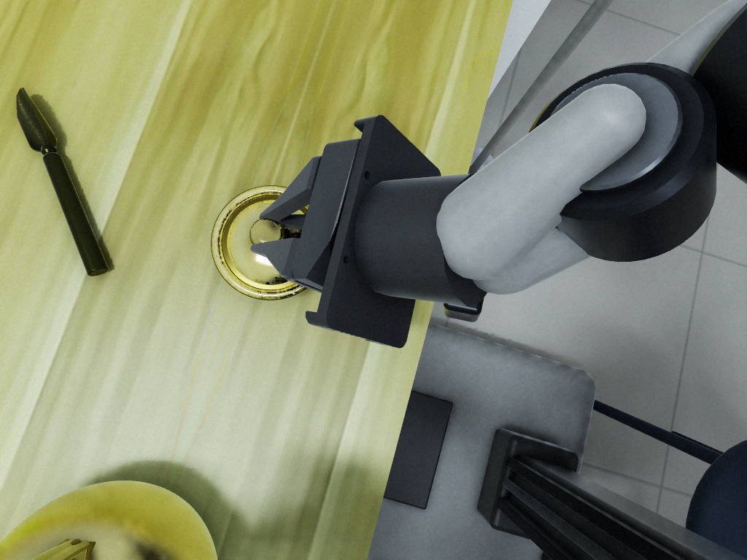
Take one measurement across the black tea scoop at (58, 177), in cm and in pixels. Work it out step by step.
Real size ≈ 15.2 cm
Opposite edges: (19, 89), (102, 274)
Apparent size = √((102 - 19)² + (274 - 89)²) = 203 px
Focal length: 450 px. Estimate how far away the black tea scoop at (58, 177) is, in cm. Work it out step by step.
Distance from the camera = focal length × real size / apparent size = 450 × 15.2 / 203 = 33.7 cm
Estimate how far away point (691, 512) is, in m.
0.634
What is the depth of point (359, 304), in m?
0.208
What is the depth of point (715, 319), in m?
1.156
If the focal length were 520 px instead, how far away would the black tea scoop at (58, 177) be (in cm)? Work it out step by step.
Distance from the camera = focal length × real size / apparent size = 520 × 15.2 / 203 = 38.9 cm
